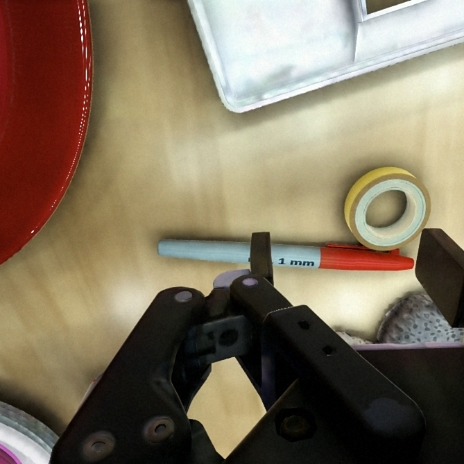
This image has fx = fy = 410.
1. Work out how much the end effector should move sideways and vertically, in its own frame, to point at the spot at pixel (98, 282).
126 mm to the left / 46 mm down.
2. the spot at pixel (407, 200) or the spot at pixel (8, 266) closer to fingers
The spot at pixel (407, 200).
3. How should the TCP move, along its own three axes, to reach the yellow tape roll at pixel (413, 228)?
49 mm to the right / 12 mm down / 47 mm forward.
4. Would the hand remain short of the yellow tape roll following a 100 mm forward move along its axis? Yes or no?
No.
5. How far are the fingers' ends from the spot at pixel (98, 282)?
145 mm.
